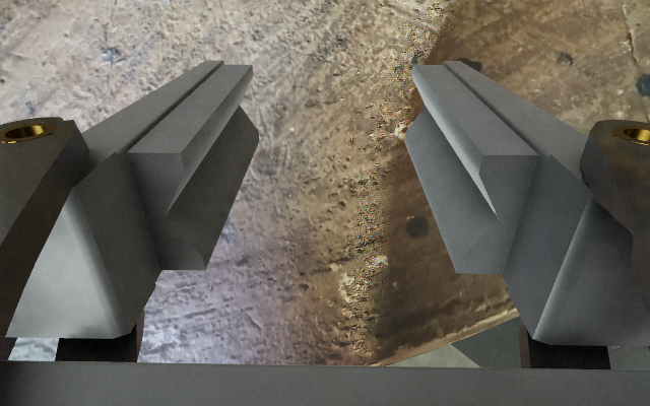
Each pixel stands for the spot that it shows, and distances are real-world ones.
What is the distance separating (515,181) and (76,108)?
18.2cm

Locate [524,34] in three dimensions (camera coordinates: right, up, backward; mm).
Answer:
(81, 69, -160)

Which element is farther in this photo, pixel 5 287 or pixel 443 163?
pixel 443 163

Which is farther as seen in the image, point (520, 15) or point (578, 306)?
point (520, 15)

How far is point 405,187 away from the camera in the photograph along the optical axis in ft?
0.539

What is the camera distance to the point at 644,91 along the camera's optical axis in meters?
0.159

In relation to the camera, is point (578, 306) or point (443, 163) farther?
point (443, 163)

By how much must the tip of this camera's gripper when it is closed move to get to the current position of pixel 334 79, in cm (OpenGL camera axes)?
(0.2, 2.4, -5.7)

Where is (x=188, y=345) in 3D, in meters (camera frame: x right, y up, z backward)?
(-0.061, -0.064, -0.176)

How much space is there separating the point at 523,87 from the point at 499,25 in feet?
0.089

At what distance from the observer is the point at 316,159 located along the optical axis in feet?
0.547

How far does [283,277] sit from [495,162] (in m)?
0.130

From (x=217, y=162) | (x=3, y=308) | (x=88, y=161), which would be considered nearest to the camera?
(x=3, y=308)

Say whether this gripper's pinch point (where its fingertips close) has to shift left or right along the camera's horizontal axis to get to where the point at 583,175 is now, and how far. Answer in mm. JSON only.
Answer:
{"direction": "right", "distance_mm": 28}

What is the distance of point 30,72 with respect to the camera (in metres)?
0.172

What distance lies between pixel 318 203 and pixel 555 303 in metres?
0.123

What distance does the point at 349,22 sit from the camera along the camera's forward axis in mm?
163

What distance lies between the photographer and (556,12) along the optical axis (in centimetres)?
15.9

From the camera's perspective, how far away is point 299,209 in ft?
0.554

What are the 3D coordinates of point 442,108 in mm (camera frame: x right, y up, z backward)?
(22, 18, -73)

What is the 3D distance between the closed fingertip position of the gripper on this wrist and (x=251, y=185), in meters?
0.073

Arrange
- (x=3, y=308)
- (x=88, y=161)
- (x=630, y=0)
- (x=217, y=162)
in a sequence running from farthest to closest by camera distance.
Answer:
(x=630, y=0), (x=217, y=162), (x=88, y=161), (x=3, y=308)

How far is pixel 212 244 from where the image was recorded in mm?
69

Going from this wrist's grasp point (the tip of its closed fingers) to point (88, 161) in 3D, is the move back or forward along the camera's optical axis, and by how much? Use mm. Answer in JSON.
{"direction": "back", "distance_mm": 58}

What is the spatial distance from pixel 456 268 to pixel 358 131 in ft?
0.357

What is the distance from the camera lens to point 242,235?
0.172 metres

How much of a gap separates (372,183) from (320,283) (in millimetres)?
49
